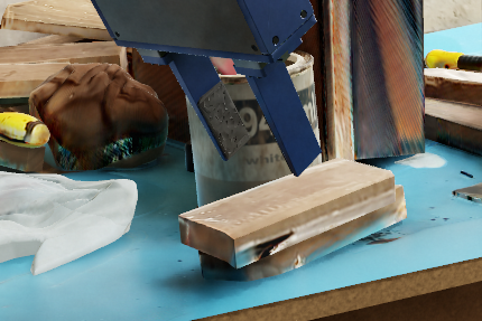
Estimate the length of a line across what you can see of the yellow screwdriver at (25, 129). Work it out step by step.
Real size ≈ 3.0 cm
Opposite edges: (25, 114), (25, 146)
Size in pixels = 146 − 114 = 32 px
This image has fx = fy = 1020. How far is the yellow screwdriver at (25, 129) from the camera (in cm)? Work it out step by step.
Distance = focal length × real size / size in pixels = 1020 × 3.0 / 32 = 95.6 cm
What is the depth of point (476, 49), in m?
1.365
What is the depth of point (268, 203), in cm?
69.5
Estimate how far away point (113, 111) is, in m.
0.943
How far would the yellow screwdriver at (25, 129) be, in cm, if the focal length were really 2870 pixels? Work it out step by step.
Distance = focal length × real size / size in pixels = 2870 × 3.0 / 32 = 269.1 cm
